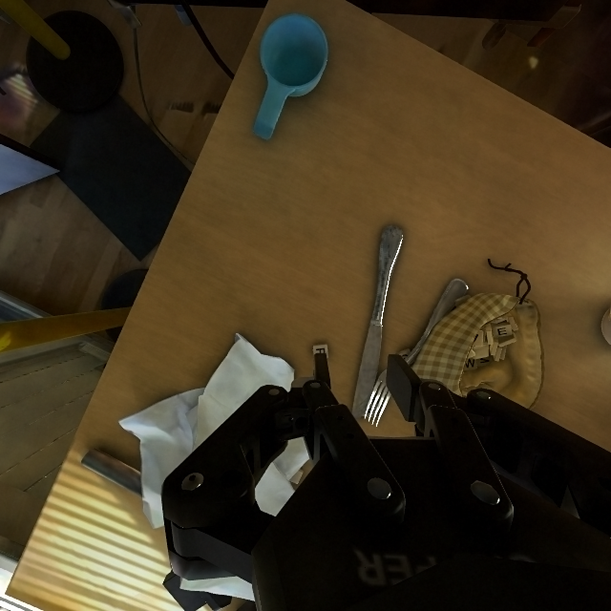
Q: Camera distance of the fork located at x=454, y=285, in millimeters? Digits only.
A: 330
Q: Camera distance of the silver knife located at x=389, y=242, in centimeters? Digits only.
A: 32.2
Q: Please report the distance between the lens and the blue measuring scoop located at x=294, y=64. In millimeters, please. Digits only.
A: 308
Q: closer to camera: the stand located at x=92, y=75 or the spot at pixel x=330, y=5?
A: spot at pixel x=330, y=5
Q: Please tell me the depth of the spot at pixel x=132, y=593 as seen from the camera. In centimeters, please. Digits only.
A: 37.6
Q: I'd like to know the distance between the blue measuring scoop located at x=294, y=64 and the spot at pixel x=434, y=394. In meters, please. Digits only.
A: 0.381
